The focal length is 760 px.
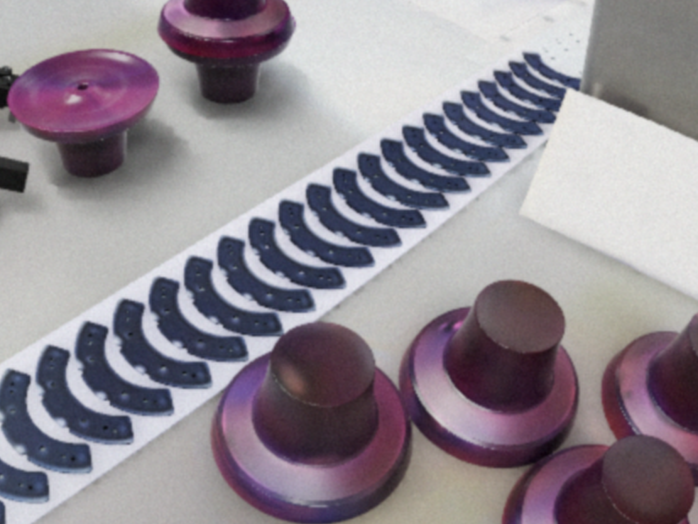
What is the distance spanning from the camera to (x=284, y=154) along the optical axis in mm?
409

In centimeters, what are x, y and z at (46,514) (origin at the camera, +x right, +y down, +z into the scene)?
(-10.8, 9.3, 24.9)

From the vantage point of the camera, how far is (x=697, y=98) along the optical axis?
12.91 inches

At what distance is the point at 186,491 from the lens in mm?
265

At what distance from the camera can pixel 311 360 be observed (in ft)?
0.838

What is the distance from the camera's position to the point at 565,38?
53.5cm

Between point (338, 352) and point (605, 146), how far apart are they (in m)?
0.190

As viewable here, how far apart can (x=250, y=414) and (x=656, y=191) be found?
22.6 cm

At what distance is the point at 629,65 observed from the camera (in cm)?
33.9

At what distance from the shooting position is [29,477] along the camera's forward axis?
255mm

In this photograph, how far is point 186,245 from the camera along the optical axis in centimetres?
35.3

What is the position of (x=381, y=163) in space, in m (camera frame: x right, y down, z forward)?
(0.018, -0.053, 0.406)

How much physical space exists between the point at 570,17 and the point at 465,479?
16.17 inches

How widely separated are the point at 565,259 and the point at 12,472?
274 millimetres

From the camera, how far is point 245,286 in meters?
0.334

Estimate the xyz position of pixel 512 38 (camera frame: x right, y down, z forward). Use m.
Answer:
(0.123, -0.162, 0.532)
